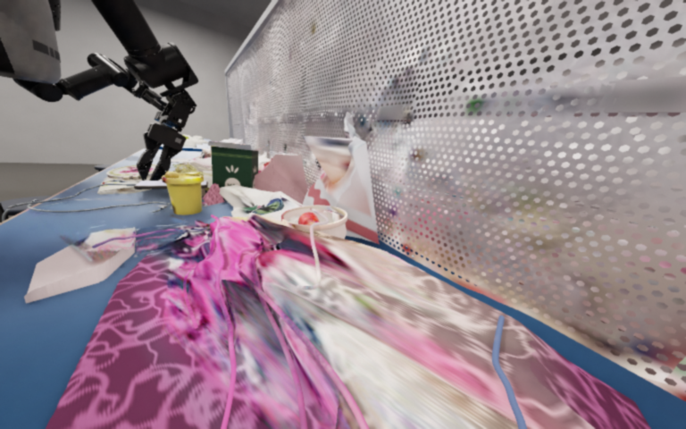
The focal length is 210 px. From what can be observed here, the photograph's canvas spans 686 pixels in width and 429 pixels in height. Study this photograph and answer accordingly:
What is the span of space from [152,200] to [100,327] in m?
0.46

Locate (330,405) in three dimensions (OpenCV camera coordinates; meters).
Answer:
(-0.009, 0.134, 0.147)

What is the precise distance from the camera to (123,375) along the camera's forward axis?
0.532 ft

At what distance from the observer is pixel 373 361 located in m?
0.15

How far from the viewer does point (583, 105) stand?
0.686 ft

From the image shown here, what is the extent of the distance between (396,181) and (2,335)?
19.07 inches

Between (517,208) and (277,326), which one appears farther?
(517,208)

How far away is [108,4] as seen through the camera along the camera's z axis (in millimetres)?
438

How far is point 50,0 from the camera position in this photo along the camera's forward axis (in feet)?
2.37

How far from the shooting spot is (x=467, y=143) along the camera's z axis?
28.7 centimetres

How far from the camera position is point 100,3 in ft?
1.43

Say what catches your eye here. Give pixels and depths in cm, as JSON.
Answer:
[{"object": "yellow container", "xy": [180, 199], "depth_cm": 46.0}, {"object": "green carton box", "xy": [226, 165], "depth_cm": 58.1}, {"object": "pale pink scrap", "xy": [92, 263], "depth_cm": 28.0}, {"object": "perforated metal screen", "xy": [656, 101], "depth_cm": 18.2}, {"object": "white pink packet", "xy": [339, 161], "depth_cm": 43.6}]

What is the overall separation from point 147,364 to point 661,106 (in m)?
0.48

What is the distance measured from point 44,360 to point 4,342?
0.05m

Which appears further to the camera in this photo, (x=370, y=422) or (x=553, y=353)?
(x=553, y=353)

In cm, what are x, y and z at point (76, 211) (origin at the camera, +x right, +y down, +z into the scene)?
(-54.9, -0.6, 43.2)

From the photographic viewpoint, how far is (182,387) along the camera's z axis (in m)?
0.16

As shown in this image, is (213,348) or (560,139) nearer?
(213,348)
